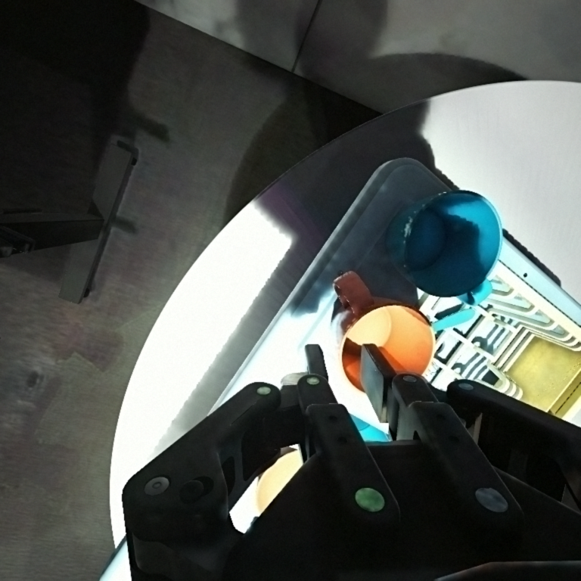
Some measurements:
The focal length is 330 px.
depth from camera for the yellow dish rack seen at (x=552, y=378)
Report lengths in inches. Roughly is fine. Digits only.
11
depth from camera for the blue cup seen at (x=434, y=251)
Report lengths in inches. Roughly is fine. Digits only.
9
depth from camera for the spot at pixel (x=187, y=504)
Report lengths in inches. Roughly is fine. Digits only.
3
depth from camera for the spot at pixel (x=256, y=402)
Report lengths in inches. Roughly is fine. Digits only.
4
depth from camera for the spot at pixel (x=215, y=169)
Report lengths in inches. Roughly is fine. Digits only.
49
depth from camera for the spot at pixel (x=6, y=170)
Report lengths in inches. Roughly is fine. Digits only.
45
